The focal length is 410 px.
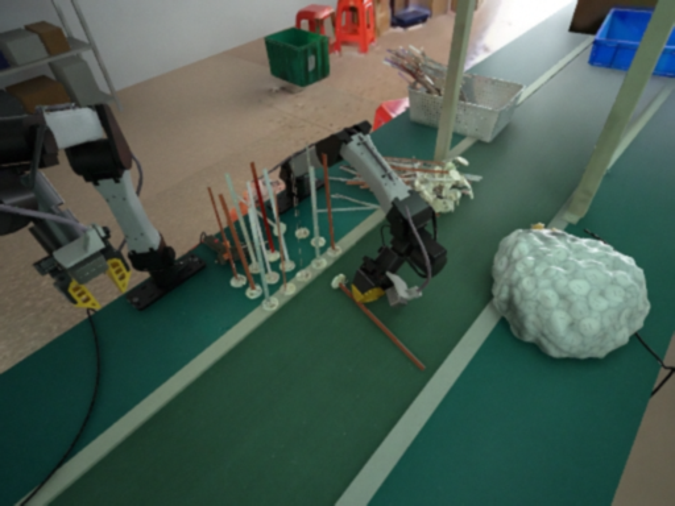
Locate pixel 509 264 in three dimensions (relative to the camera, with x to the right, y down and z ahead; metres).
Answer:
(0.380, 0.025, 0.910)

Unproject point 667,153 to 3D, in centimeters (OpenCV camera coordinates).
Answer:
(110.1, -33.2, 137.3)

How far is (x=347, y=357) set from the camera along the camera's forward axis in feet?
2.915

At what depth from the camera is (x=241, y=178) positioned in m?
2.699

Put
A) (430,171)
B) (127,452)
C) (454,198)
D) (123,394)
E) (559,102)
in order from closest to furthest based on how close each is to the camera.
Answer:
(127,452)
(123,394)
(454,198)
(430,171)
(559,102)

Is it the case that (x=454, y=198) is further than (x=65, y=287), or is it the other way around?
(x=454, y=198)

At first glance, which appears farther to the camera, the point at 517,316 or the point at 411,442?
the point at 517,316

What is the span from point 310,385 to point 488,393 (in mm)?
353

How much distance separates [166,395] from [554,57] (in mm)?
2229

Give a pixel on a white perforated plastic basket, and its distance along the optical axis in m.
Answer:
(489, 123), 1.422 m

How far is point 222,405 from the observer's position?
32.49 inches

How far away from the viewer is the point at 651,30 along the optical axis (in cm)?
84.3

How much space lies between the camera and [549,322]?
2.646 ft

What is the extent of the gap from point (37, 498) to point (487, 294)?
3.209ft

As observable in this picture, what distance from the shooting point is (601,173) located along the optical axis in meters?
1.060

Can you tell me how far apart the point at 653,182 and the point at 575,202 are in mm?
335

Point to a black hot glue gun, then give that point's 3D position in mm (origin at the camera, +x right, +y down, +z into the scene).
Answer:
(220, 256), at (-307, 9, 1085)

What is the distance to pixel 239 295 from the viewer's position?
3.339 ft

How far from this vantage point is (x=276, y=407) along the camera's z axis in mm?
816
